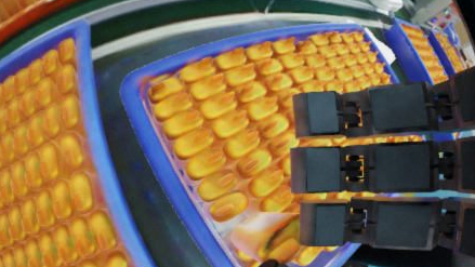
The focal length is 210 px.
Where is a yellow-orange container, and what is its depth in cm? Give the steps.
Location: (202, 190)
Edges: (209, 176), (221, 196)
Size in the image = sqrt((221 - 209)^2 + (196 - 176)^2) = 23 px
True size: about 2.3 cm
Distance = focal length * true size / size in the image = 210 * 2.3 / 23 = 21.0 cm
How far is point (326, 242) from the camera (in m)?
0.104
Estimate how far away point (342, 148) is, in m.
0.109
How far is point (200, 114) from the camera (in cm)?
21.2
